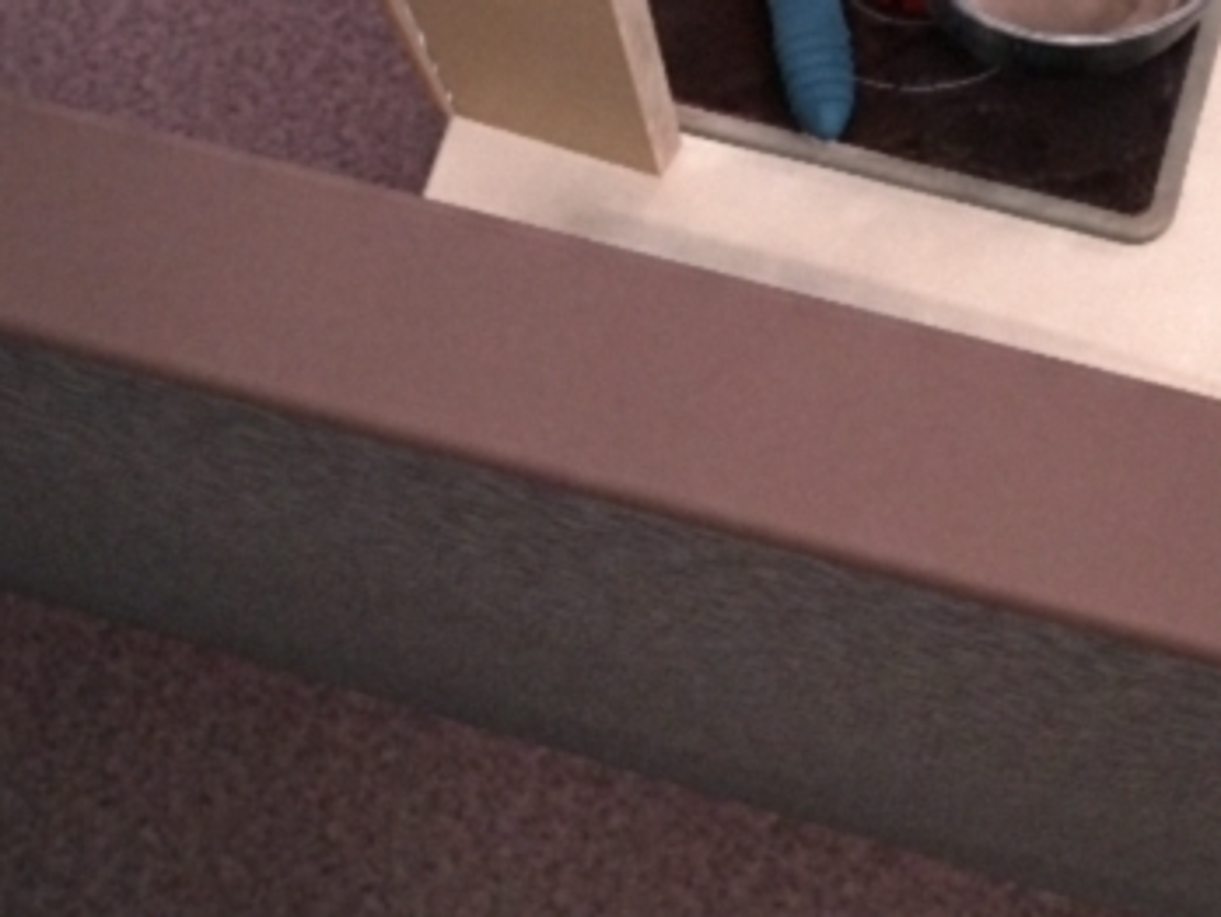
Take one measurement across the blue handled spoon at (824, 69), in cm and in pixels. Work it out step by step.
Actual size ≈ 2.3 cm
Endpoints: (780, 73), (852, 67)
Size in pixels = √((852 − 780)² + (73 − 67)²) = 72 px
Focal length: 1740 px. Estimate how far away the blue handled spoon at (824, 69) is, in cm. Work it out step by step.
Distance from the camera = focal length × actual size ÷ size in pixels = 1740 × 2.3 ÷ 72 = 55.6 cm
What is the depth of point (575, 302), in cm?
30.0
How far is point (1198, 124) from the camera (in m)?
0.554
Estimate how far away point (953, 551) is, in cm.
28.6
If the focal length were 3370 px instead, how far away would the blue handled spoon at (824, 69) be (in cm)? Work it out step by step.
Distance from the camera = focal length × actual size ÷ size in pixels = 3370 × 2.3 ÷ 72 = 107.7 cm
